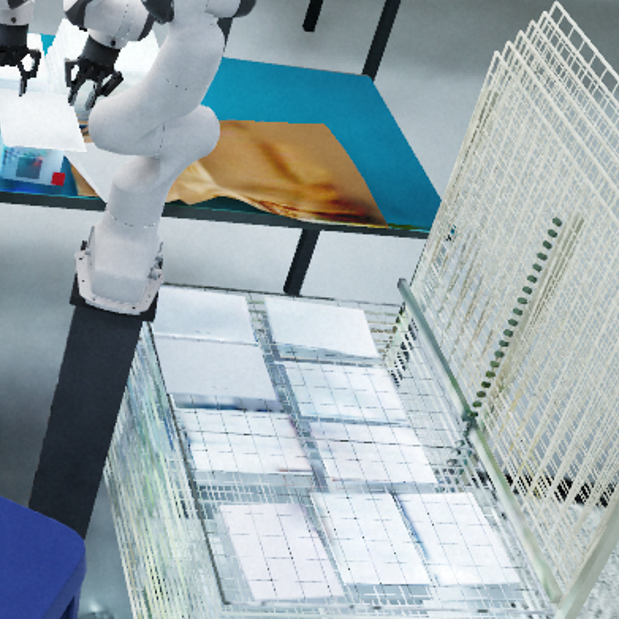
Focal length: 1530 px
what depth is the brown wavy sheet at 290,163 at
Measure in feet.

12.1 feet or so.

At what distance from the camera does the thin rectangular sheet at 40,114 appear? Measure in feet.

About 10.8 feet from the camera.

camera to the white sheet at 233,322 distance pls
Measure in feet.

Estimated at 11.1 feet.

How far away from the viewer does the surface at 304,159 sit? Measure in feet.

Around 12.2 feet.

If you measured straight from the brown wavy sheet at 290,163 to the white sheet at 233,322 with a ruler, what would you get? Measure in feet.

Somewhere around 1.6 feet.

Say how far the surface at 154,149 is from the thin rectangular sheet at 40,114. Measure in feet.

Somewhere around 1.6 feet.

